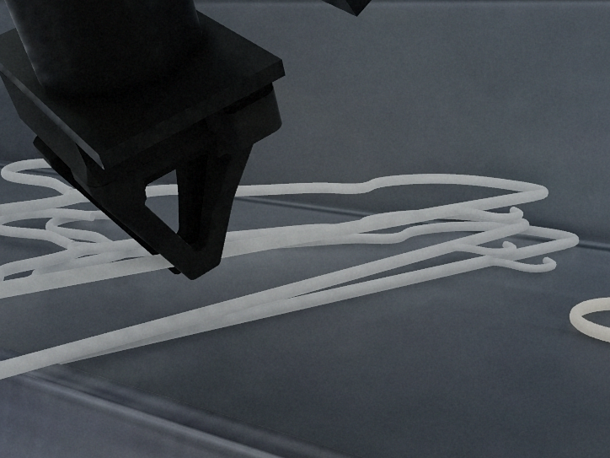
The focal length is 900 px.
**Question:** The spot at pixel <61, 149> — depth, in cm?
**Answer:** 31.0 cm

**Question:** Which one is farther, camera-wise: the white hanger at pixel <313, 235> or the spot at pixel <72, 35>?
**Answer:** the white hanger at pixel <313, 235>

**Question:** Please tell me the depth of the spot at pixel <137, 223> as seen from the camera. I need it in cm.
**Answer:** 32.0 cm

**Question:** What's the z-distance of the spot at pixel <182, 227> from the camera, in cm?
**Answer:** 36.3 cm

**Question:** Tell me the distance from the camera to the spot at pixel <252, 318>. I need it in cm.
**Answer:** 38.1 cm

